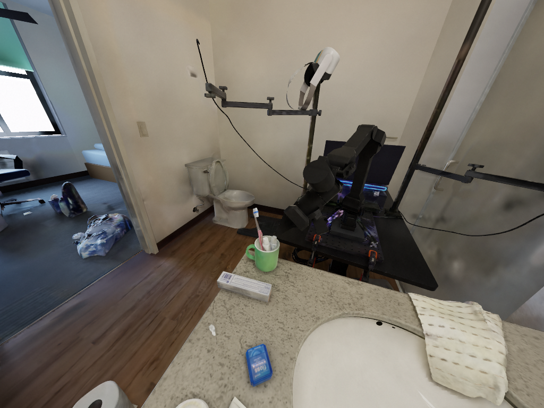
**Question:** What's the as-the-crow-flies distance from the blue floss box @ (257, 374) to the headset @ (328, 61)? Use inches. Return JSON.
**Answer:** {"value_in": 40.5}

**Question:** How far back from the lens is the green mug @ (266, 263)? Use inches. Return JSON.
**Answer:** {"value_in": 19.4}

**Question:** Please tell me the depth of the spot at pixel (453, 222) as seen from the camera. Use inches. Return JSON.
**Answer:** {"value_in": 41.8}

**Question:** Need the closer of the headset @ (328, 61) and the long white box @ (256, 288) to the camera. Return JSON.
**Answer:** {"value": "long white box"}

